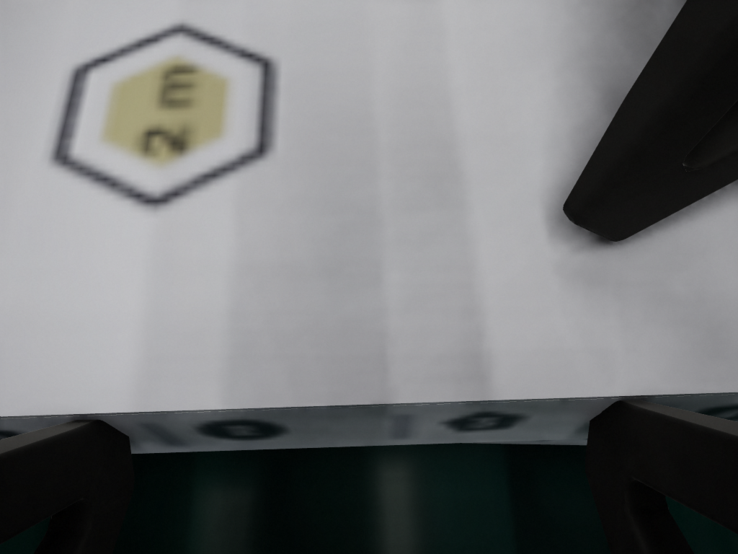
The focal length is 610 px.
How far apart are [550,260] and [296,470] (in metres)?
0.093

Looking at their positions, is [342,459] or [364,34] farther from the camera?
[342,459]

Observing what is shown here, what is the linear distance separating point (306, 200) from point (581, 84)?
0.054 meters

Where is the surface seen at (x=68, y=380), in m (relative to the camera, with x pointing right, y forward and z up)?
(-0.043, 0.087, -0.015)

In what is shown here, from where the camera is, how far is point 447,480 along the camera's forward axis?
0.508 feet

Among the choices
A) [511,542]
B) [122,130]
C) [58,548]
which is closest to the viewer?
[58,548]

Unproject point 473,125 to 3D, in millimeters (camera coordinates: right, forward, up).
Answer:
(18, 106, 26)

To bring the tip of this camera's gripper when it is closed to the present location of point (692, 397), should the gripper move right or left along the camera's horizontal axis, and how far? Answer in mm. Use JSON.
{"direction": "right", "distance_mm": 48}

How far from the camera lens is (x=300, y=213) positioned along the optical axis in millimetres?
99

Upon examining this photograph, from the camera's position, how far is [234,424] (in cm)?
9.3

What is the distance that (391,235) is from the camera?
9.7cm

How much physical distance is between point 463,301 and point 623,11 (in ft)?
0.230

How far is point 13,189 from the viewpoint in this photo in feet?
0.333

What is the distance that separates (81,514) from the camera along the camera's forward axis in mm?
85

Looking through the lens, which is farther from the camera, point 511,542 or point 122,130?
point 511,542

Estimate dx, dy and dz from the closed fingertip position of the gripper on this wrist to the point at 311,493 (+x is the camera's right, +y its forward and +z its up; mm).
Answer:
(-13, 55, -28)

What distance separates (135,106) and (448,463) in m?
0.111

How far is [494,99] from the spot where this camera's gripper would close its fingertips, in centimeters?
6.3

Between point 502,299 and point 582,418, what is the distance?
0.94 inches

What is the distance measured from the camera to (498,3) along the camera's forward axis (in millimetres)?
119

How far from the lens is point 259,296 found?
0.303 ft

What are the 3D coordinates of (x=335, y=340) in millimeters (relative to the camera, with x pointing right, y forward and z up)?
(-5, 89, -9)

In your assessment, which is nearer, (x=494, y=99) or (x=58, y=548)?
(x=58, y=548)

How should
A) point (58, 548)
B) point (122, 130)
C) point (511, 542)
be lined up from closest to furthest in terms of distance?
point (58, 548) < point (122, 130) < point (511, 542)

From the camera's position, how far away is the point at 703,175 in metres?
0.085

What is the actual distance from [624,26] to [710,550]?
0.123 metres

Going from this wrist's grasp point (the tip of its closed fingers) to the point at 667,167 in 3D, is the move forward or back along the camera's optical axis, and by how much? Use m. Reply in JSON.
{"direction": "back", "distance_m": 0.019}
